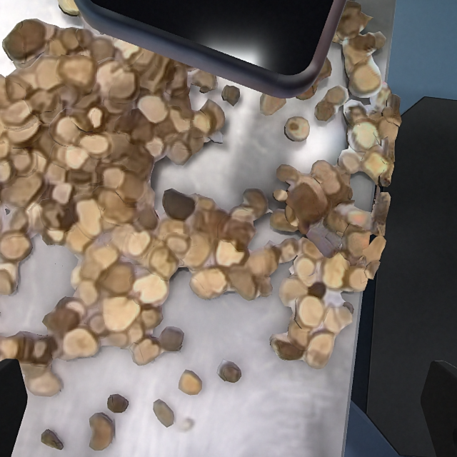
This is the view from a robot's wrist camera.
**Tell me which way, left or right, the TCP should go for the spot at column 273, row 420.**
Right

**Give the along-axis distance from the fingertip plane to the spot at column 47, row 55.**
14.5 centimetres

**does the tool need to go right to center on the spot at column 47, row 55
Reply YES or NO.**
NO

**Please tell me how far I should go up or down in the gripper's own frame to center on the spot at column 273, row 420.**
9.7 centimetres down

